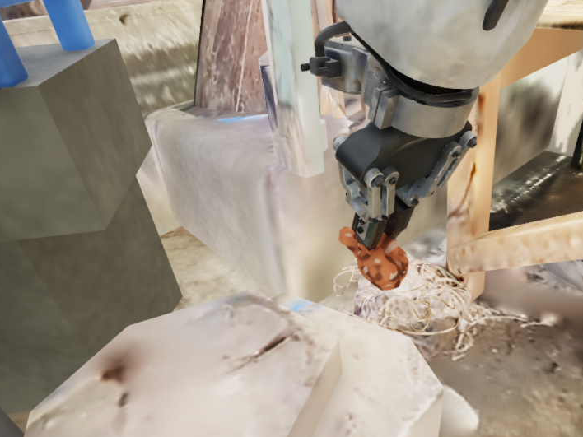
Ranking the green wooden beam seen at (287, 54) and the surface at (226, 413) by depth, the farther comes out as the green wooden beam seen at (287, 54).
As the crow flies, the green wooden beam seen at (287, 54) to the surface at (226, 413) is 0.337 m.
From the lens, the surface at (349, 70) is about 0.255 m away.
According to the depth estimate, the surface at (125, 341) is 0.416 m from the camera.
